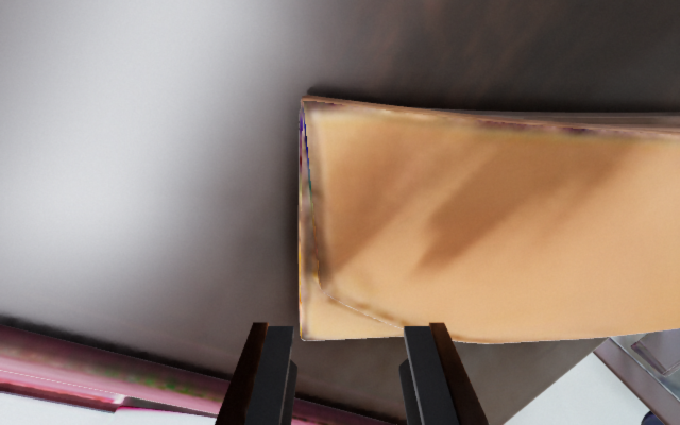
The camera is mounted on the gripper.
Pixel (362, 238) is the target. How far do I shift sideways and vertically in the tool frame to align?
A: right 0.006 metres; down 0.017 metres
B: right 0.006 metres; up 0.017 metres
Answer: B: right 0.006 metres; up 0.017 metres
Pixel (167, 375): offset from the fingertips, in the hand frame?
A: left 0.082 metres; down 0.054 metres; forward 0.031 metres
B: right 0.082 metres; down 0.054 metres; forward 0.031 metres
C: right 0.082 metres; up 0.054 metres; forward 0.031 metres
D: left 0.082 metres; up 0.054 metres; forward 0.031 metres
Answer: A: left 0.082 metres; down 0.054 metres; forward 0.031 metres
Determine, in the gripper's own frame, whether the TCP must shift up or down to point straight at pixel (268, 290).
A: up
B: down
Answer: B: down
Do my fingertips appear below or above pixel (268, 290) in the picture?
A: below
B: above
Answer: A: below
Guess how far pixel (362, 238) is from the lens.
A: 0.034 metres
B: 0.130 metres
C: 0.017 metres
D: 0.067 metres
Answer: B: 0.130 metres
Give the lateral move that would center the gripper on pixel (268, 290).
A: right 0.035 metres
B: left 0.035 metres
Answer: B: left 0.035 metres
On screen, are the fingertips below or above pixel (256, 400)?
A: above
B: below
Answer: A: above
